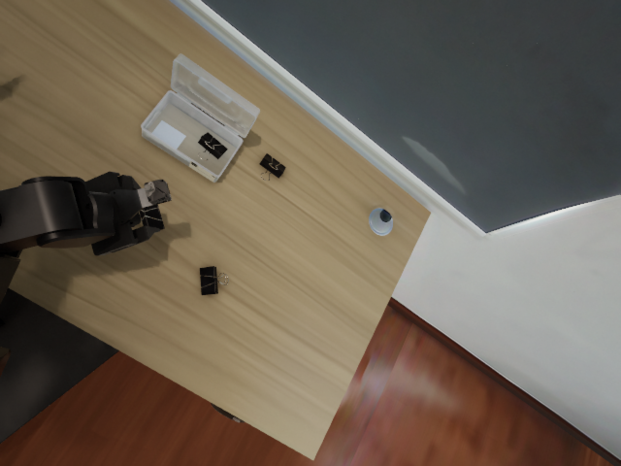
Determine whether the clear plastic box at (185, 123) is located at a distance greater than 110cm from the camera. True or false?
false
What's the distance between the clear plastic box at (185, 123) and the black binder clip at (207, 276)? A rough figure will do.
about 30cm
For my depth test, please say which of the black binder clip at (207, 276) and the spot at pixel (108, 211) is the farther object.
the black binder clip at (207, 276)
Judging by depth only, is the spot at pixel (64, 359) nearer to the viewer than the spot at pixel (130, 180)? True or false?
false
depth from camera for the spot at pixel (52, 338)
A rough figure will do.
about 104cm
Range to the spot at pixel (107, 186)? A rough figure will do.
about 54cm
The spot at pixel (61, 228) and the spot at pixel (135, 183): which of them is farther from the lens?
the spot at pixel (135, 183)
